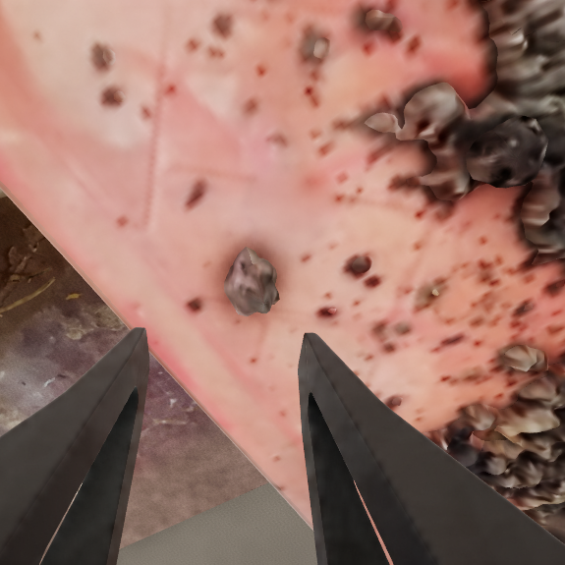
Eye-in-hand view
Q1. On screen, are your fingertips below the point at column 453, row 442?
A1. No

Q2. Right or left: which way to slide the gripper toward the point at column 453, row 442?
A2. Right

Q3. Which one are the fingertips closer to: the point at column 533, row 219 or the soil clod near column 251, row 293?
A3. The soil clod near column 251, row 293

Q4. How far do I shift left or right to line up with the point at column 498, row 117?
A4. Right by 7.7 centimeters

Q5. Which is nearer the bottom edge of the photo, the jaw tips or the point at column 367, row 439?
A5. The point at column 367, row 439

